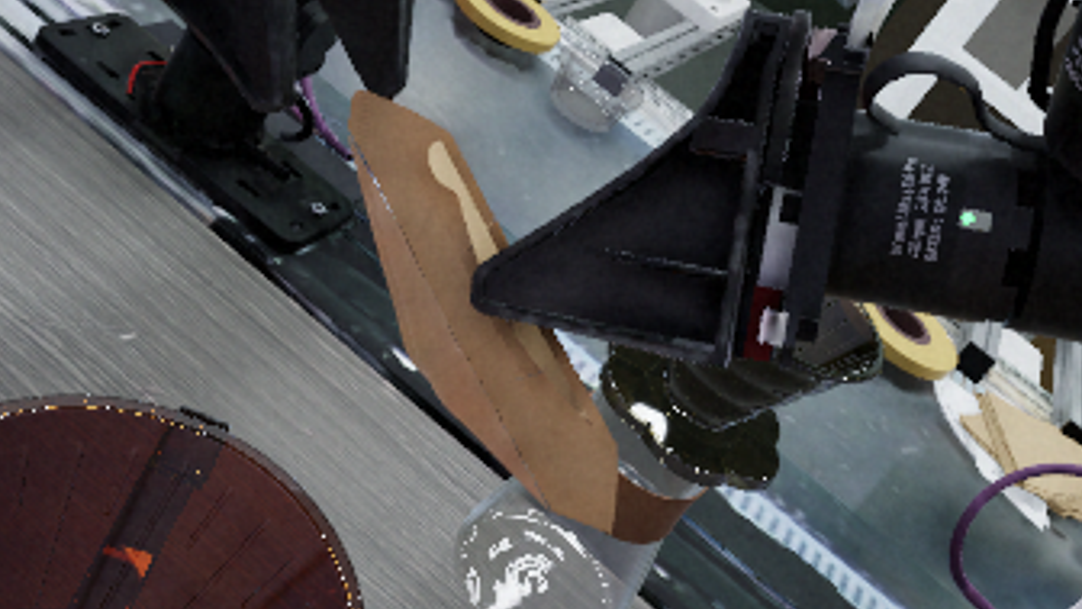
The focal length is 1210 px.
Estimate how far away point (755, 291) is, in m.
0.341
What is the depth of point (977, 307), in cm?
34.6
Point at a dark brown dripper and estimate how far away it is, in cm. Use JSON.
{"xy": [207, 594], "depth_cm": 28.4}
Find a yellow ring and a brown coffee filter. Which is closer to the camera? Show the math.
Yellow ring: at (523, 24), depth ≈ 107.0 cm
Brown coffee filter: at (449, 356), depth ≈ 39.7 cm
Compare the depths: 39.7 < 107.0
Closer to the camera: brown coffee filter
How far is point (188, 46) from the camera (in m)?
0.673
